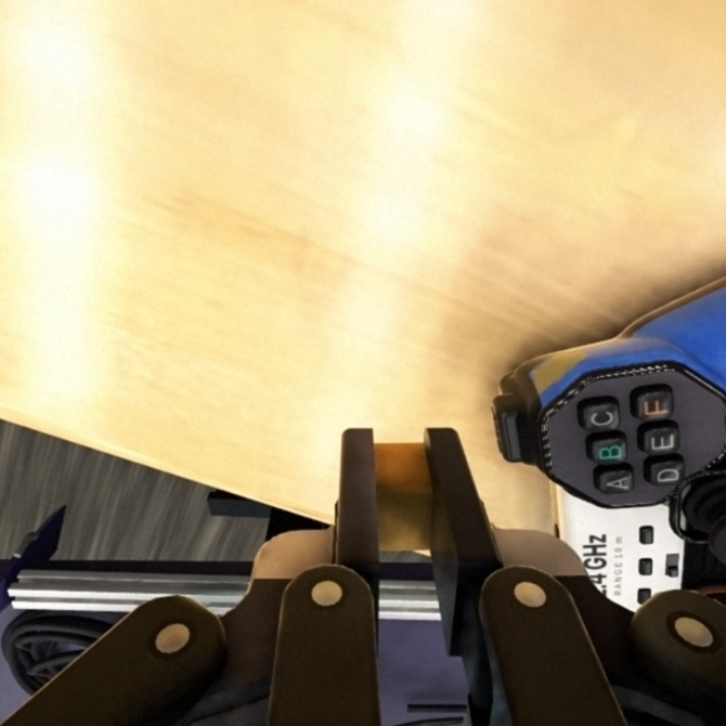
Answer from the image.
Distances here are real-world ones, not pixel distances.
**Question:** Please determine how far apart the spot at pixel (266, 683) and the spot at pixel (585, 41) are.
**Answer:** 6.1 inches

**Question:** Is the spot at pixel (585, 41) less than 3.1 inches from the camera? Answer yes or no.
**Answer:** No

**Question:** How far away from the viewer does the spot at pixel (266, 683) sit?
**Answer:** 2.6 inches

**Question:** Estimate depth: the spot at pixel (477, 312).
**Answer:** 6.7 inches

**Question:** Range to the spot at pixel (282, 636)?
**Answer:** 2.6 inches

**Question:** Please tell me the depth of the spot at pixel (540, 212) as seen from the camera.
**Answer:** 6.2 inches

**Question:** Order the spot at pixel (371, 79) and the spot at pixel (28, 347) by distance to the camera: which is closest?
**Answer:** The spot at pixel (371, 79)

